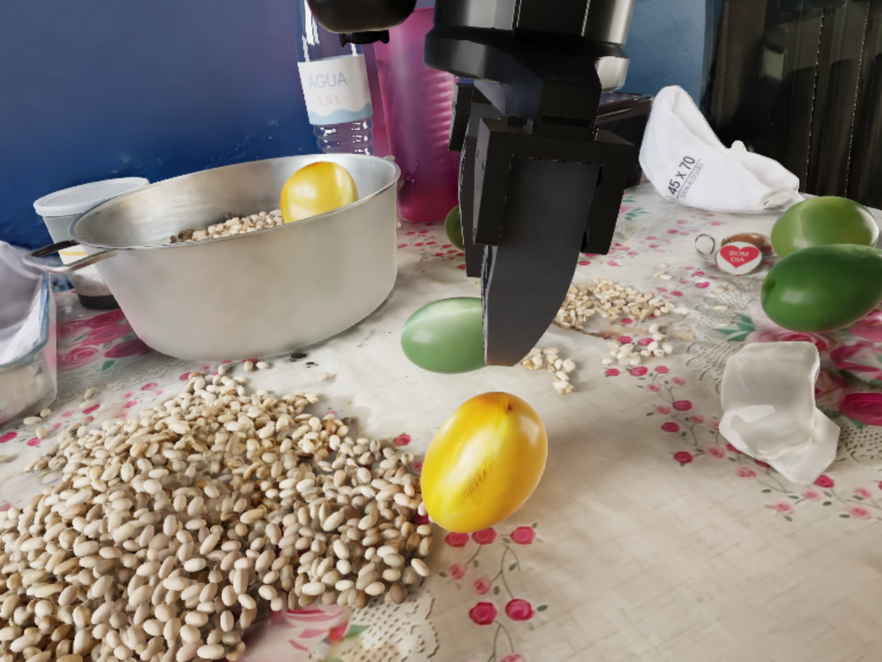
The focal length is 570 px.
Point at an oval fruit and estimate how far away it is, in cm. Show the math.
Location: (474, 478)
Edges: (432, 520), (532, 407)
Apparent size = √((532 − 432)² + (520 − 407)²) = 151 px
Physical size ≈ 7.3 cm
Distance from the camera = focal length × physical size ÷ apparent size = 570 × 7.3 ÷ 151 = 27.6 cm
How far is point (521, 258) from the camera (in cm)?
17.0
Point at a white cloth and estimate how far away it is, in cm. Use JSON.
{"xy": [673, 152], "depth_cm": 67.0}
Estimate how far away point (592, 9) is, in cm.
17.5
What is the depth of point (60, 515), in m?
0.302
